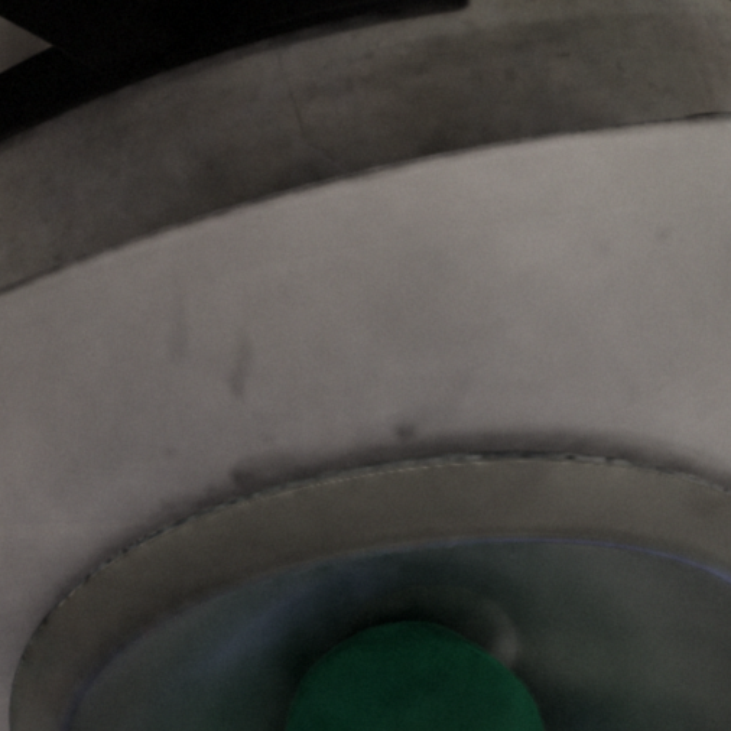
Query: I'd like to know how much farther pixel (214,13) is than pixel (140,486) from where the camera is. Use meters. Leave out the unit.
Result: 0.361
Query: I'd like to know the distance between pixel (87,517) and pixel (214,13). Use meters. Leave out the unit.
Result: 0.499
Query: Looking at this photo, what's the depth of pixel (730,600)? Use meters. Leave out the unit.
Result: 0.079
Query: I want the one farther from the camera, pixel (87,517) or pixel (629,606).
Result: pixel (629,606)
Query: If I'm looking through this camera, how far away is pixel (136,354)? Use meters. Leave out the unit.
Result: 0.060
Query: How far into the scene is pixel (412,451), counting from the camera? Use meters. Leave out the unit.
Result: 0.061
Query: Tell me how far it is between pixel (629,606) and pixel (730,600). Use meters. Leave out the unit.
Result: 0.035
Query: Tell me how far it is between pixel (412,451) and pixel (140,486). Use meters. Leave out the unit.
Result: 0.032
